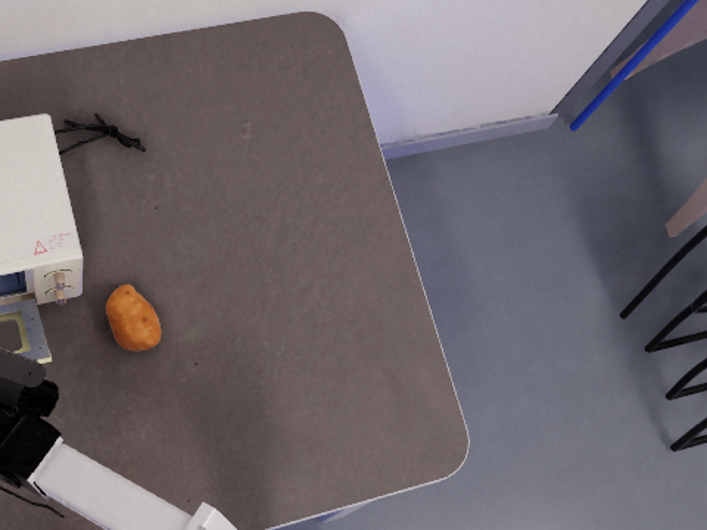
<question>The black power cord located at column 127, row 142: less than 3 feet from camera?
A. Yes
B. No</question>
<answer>B</answer>
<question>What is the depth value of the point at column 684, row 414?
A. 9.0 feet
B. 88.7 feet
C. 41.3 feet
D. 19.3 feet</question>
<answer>A</answer>
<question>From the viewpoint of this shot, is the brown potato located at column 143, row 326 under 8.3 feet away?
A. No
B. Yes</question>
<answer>B</answer>
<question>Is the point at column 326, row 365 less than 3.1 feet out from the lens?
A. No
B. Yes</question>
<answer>A</answer>
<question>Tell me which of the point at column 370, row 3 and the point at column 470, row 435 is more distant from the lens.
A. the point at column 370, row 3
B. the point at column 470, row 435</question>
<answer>B</answer>
